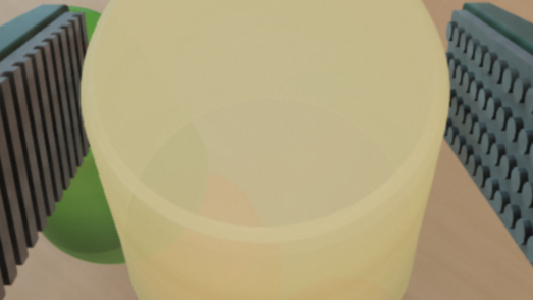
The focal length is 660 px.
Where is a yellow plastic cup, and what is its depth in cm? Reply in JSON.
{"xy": [284, 257], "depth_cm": 9.2}
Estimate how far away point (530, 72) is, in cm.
8.0
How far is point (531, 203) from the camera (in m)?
0.077
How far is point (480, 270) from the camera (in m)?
0.348
